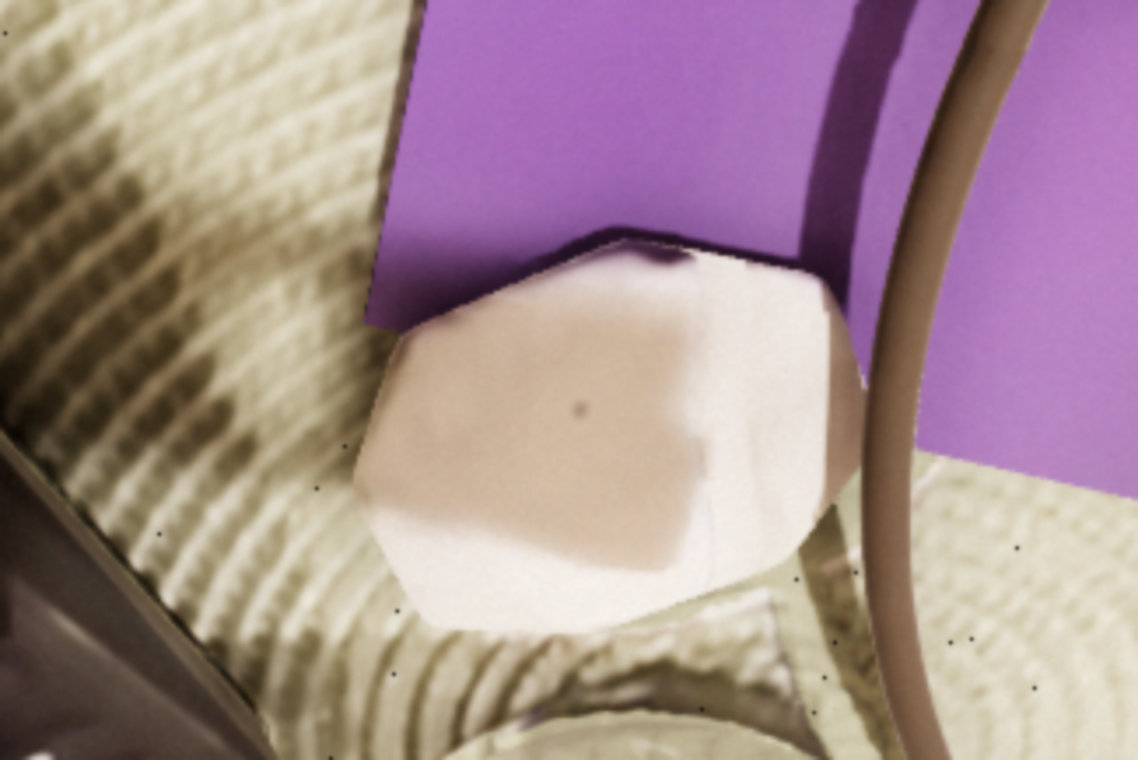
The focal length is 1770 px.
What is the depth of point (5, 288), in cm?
19.1
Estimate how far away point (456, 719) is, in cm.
22.6
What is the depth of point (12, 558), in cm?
18.9
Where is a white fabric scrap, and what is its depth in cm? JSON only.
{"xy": [523, 422], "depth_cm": 18.7}
